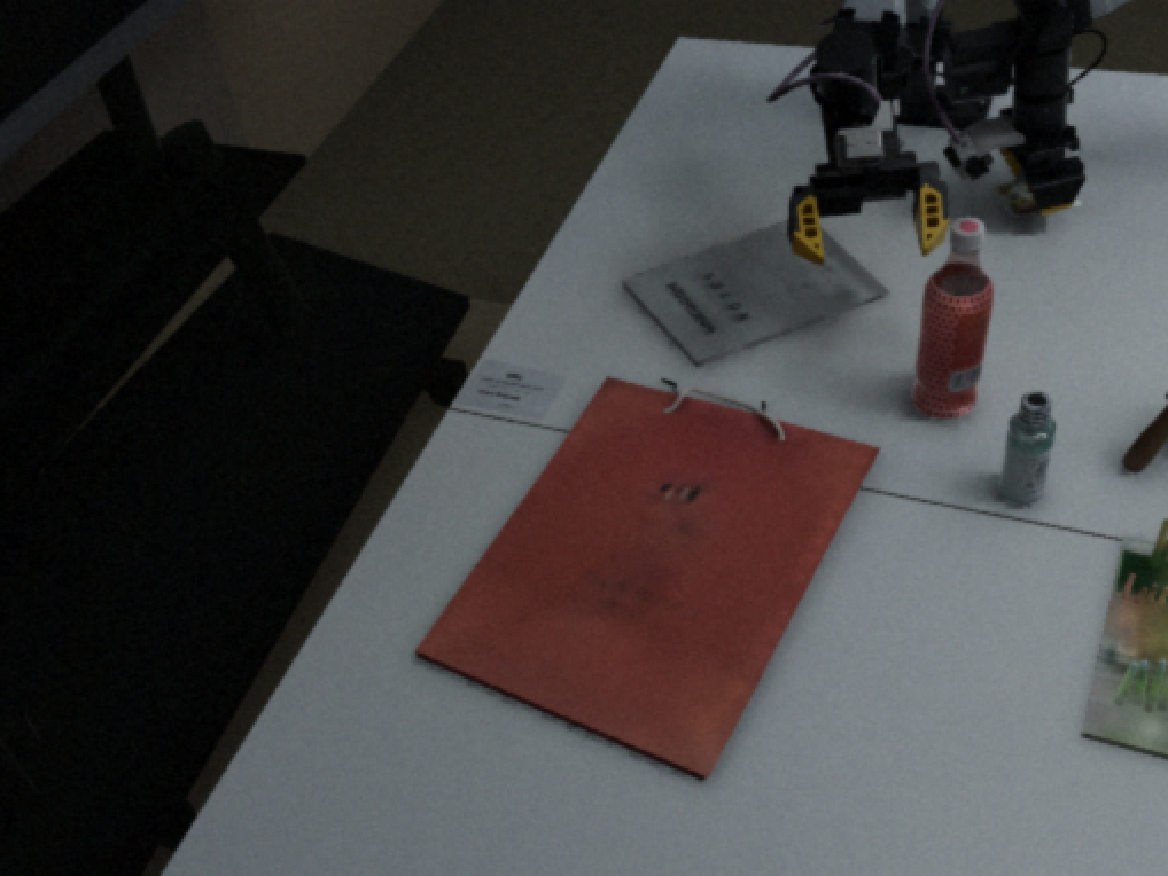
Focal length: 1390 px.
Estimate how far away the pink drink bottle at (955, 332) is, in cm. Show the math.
Actual size: about 6.0 cm
Edge pixels: (920, 329), (986, 336)
Size in pixels = sqrt((986 - 920)^2 + (336 - 329)^2) = 66 px
Depth = focal length * actual size / size in pixels = 1390 * 6.0 / 66 = 126.4 cm
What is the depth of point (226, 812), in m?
1.176
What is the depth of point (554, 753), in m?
1.173
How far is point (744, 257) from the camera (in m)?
1.609
